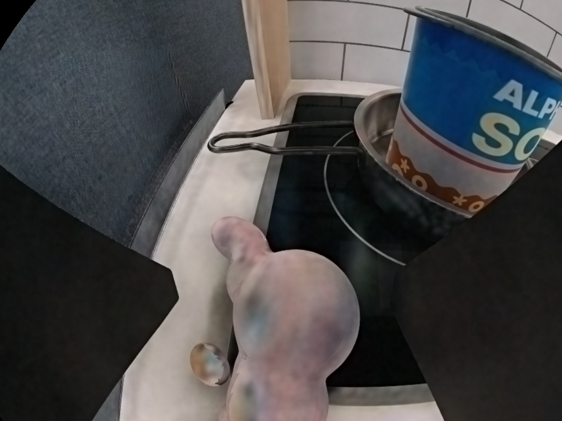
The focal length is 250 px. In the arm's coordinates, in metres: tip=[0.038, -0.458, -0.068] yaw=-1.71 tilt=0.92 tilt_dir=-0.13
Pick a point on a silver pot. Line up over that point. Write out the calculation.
Silver pot: pixel (435, 215)
Spot straight below the gripper: (284, 304)
Gap right in the image ~ 0.056 m
Gap up in the image ~ 0.026 m
Image right, in the arm's axes = (cos(yaw), sin(yaw)) = (cos(-1.71), sin(-1.71)) = (-0.139, -0.990)
Image up, in the arm's axes = (-sin(yaw), cos(yaw)) = (0.990, -0.139)
Move = gap right * image right + gap up * image up = 0.056 * (-0.139, -0.990) + 0.026 * (0.990, -0.139) = (0.018, -0.059) m
New position = tip + move = (0.038, -0.458) + (0.018, -0.059) = (0.056, -0.517) m
Distance to move = sqrt(0.018**2 + (-0.059)**2) = 0.062 m
Already lined up (within 0.02 m)? 0.062 >= 0.02, so no
